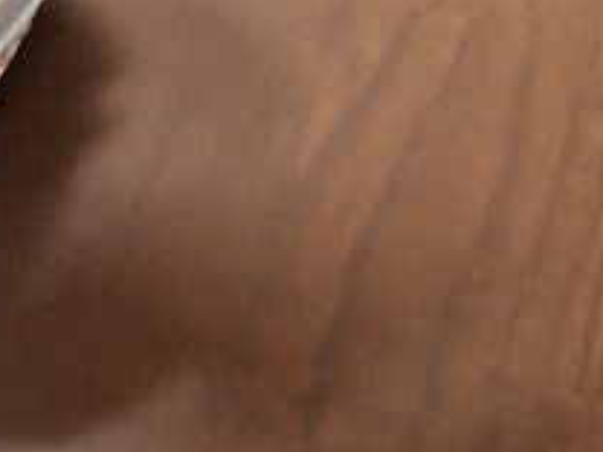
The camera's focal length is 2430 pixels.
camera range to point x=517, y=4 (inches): 26.8
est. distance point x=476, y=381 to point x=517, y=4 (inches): 5.0
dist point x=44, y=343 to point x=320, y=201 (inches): 3.3
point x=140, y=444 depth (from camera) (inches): 22.9
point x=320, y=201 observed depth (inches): 24.9
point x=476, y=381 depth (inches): 23.8
